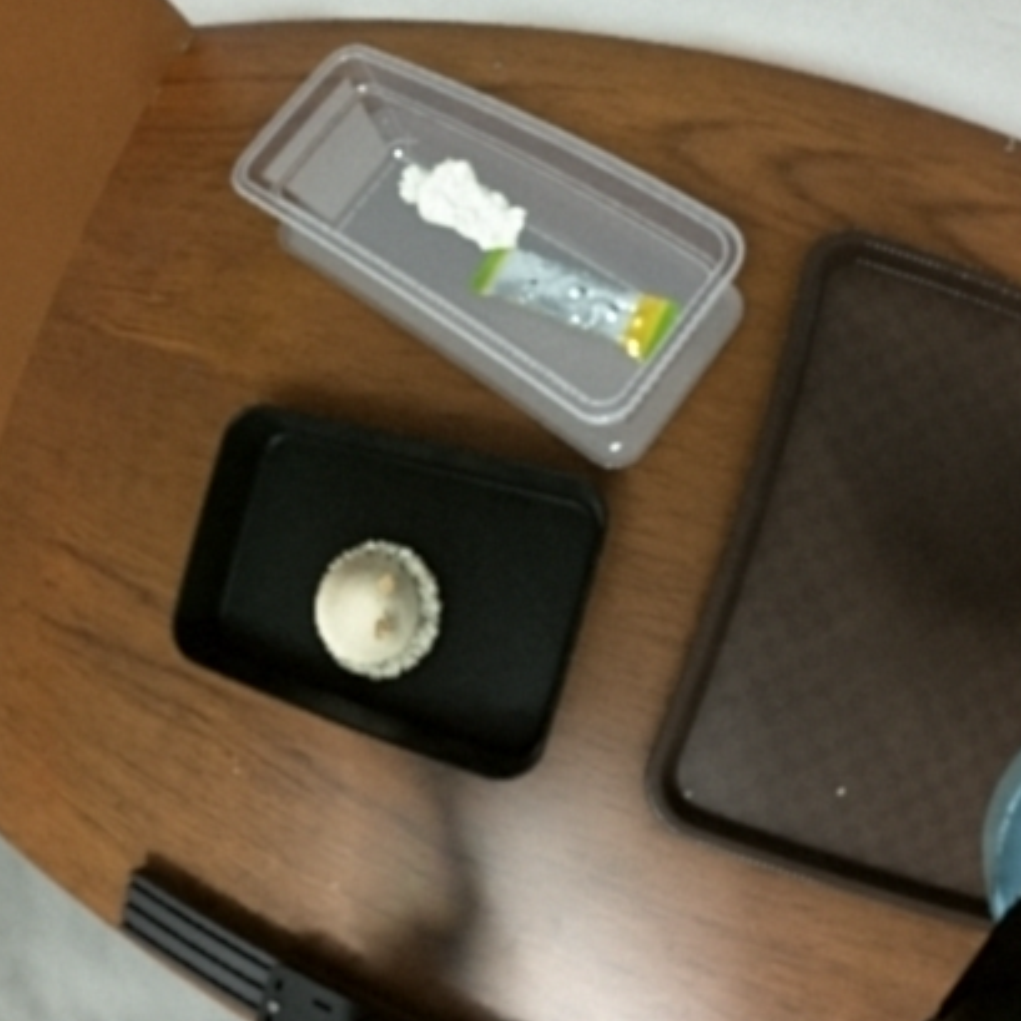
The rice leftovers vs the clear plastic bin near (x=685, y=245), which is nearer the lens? The clear plastic bin
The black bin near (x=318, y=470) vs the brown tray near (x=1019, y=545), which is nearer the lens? The brown tray
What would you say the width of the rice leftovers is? Roughly 8.3 cm
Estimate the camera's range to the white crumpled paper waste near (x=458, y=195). Roughly 50.9 cm
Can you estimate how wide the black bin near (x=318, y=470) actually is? Roughly 19.1 cm
